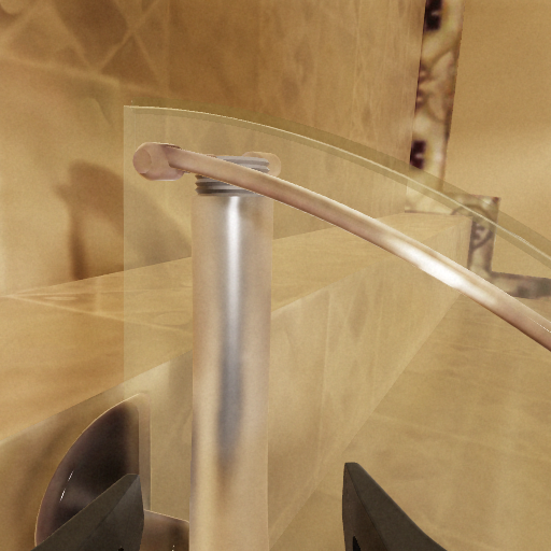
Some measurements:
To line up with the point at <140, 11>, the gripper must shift left.
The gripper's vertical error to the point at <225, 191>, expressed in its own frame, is 6 centimeters up.
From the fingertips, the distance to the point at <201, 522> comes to 3 centimeters.
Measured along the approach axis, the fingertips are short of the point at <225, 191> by 4 centimeters.
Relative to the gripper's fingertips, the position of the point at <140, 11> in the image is higher.
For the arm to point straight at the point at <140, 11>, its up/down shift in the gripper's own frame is 14 centimeters up.
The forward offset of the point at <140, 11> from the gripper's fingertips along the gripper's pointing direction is 33 centimeters.
